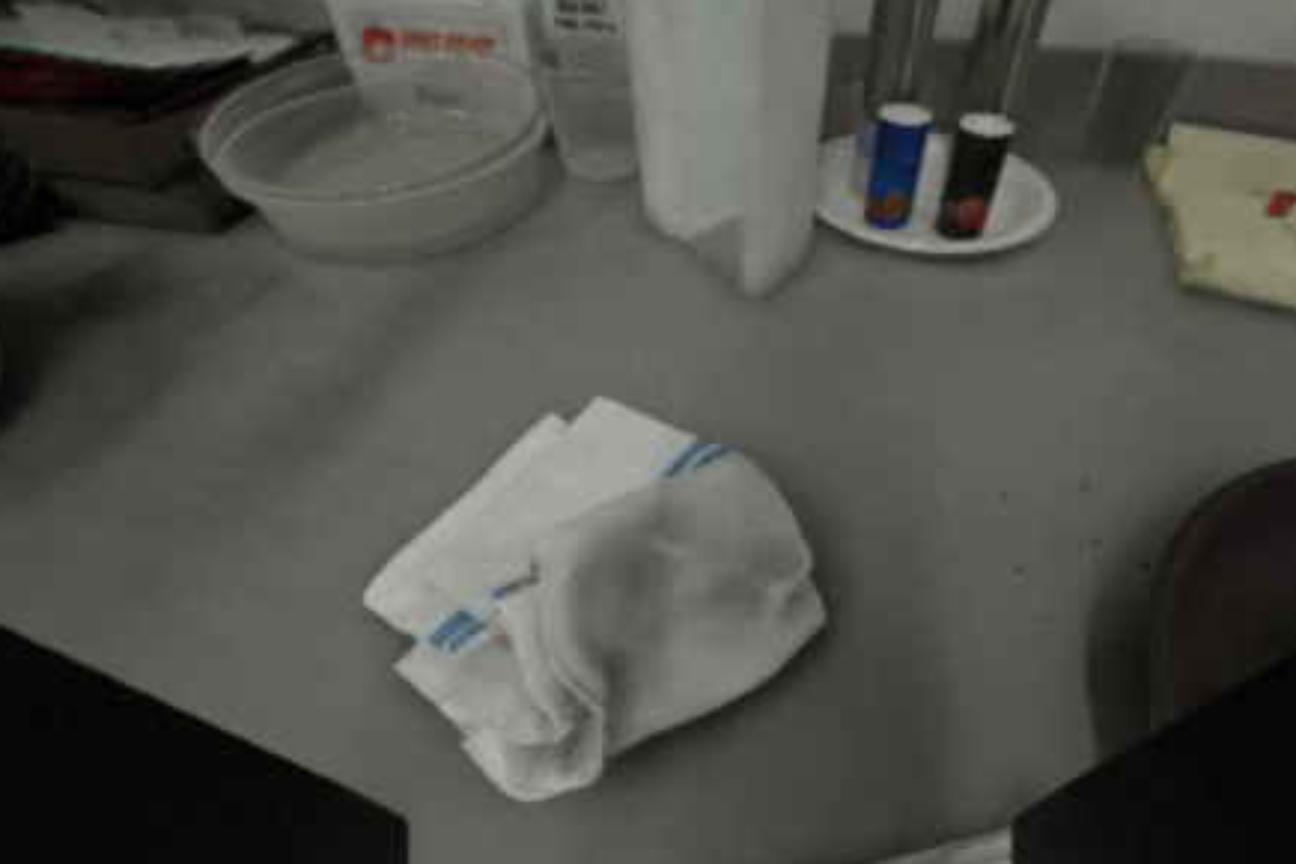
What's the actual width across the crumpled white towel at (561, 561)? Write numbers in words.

One hundred sixty-two millimetres

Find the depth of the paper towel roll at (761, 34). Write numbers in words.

Three hundred fifty-eight millimetres

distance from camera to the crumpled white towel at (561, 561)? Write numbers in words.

Two hundred twenty millimetres

